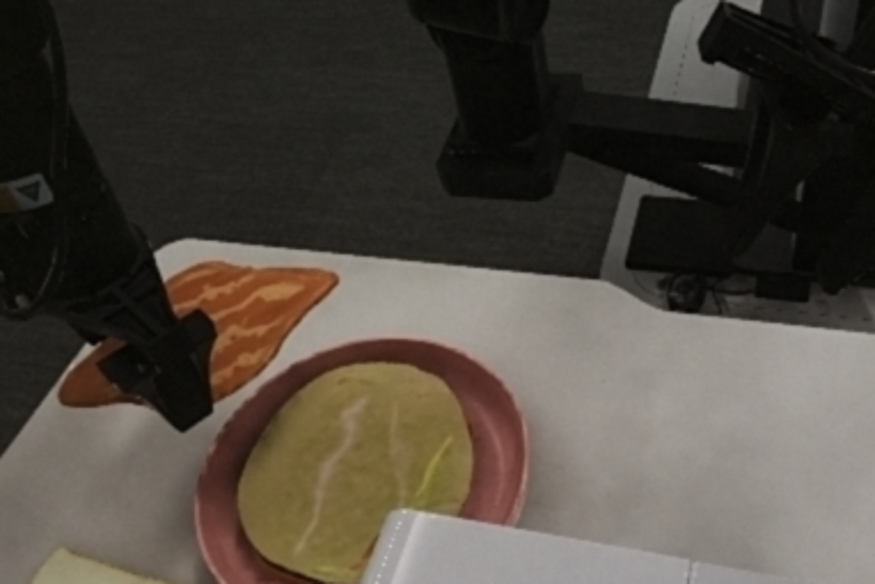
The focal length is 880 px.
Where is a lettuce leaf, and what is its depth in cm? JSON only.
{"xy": [326, 523], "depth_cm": 53.4}
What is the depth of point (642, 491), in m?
0.554
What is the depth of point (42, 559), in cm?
56.8
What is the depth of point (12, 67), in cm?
35.8
